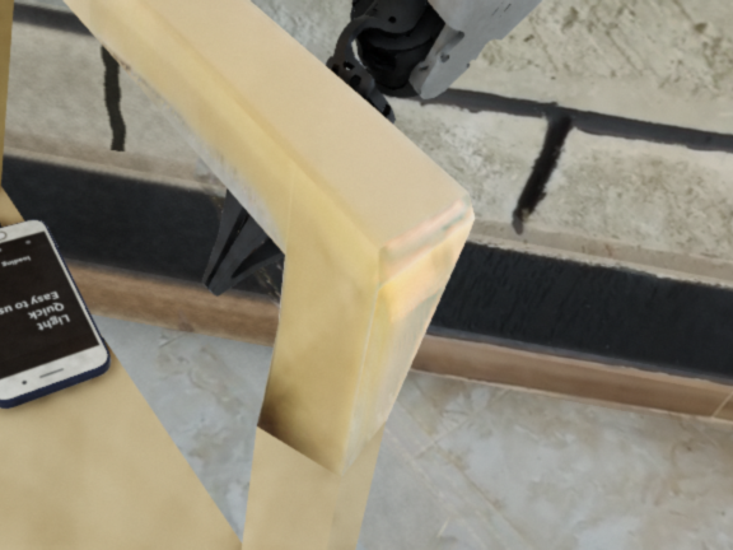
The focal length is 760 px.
If I drew a straight line from point [358, 220] to the white smartphone located at [23, 271], how long would it be?
(A) 13.1 inches
(B) 7.6 inches
=> (A) 13.1 inches
Tell me the depth offset from point [272, 516] to point [173, 474].
(A) 2.8 inches
(B) 1.4 inches
(C) 5.8 inches
=> (A) 2.8 inches
How far from the camera would you say the white smartphone located at [23, 271] is?
(A) 65.7 inches
(B) 29.7 inches
(C) 44.1 inches
(D) 19.9 inches
=> (D) 19.9 inches
Which one is less deep in the scene, point [358, 220] or point [519, 229]?
(A) point [358, 220]
(B) point [519, 229]
=> (A) point [358, 220]
What's the camera's distance to point [264, 374]?
(A) 39.3 inches
(B) 24.5 inches
=> (A) 39.3 inches
What's the distance from my viewpoint to point [121, 345]?
(A) 12.2 inches
(B) 69.3 inches
(C) 21.8 inches
(D) 38.9 inches
=> (D) 38.9 inches
What's the 3D distance point [173, 474] to point [519, 229]?
(A) 5.1 inches
(B) 22.5 inches
(C) 10.7 inches
(D) 47.4 inches
=> (B) 22.5 inches
